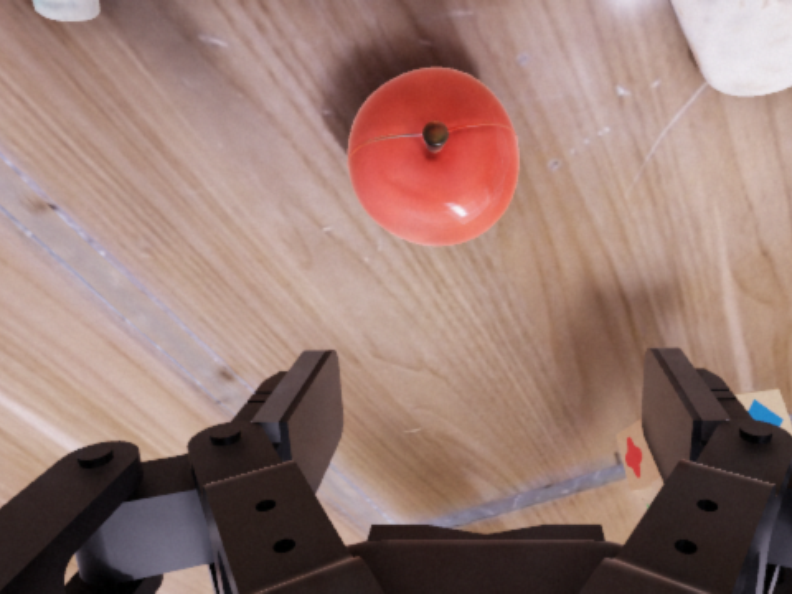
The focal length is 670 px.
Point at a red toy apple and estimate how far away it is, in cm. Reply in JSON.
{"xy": [457, 182], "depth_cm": 20.7}
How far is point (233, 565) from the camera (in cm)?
7.4
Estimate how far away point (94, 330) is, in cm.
30.6
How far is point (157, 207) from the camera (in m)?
0.265
